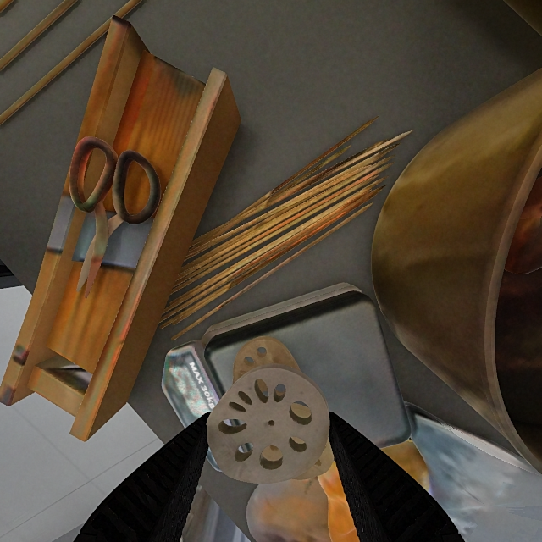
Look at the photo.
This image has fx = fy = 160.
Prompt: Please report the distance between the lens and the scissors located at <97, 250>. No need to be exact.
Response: 5 inches

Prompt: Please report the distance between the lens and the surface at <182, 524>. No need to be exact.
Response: 3 inches

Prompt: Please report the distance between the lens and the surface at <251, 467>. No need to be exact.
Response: 4 inches

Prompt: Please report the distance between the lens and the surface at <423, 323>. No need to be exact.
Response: 4 inches

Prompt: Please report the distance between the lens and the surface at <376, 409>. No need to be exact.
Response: 6 inches

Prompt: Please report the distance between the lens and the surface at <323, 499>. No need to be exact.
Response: 8 inches

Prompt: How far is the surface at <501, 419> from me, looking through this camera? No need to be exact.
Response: 3 inches

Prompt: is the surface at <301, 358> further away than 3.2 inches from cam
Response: yep

